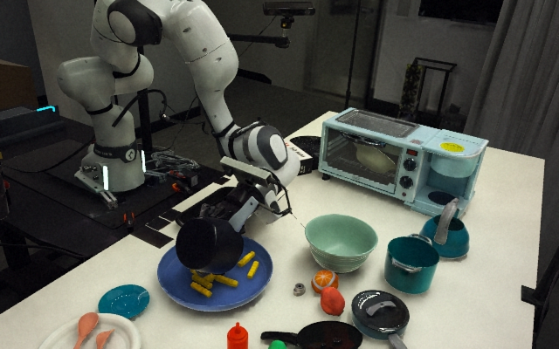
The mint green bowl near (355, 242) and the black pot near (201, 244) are 40.4 cm apart.
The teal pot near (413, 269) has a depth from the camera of 89.0 cm.
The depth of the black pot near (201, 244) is 81.9 cm.
